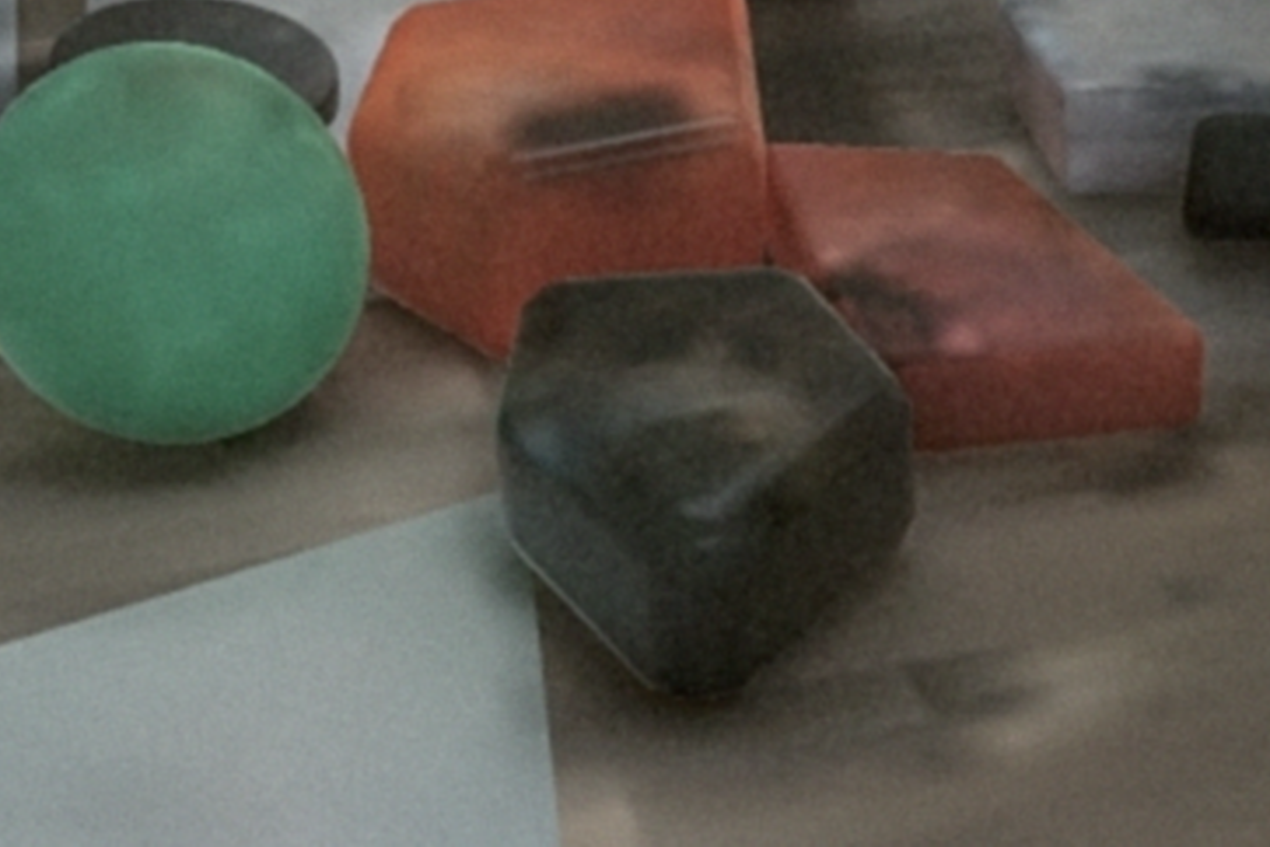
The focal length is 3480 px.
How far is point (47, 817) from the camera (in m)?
0.521
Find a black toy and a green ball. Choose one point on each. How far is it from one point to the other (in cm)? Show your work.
Black toy: pixel (659, 435), depth: about 55.0 cm
Green ball: pixel (197, 211), depth: about 58.7 cm
Gap across the image: about 8.6 cm
Depth gap = 58.7 - 55.0 = 3.7 cm
Straight-line distance = sqrt(gap across the image^2 + depth gap^2) = sqrt(8.6^2 + 3.7^2) = 9.4 cm
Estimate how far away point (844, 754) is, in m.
0.529
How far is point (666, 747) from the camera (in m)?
0.532
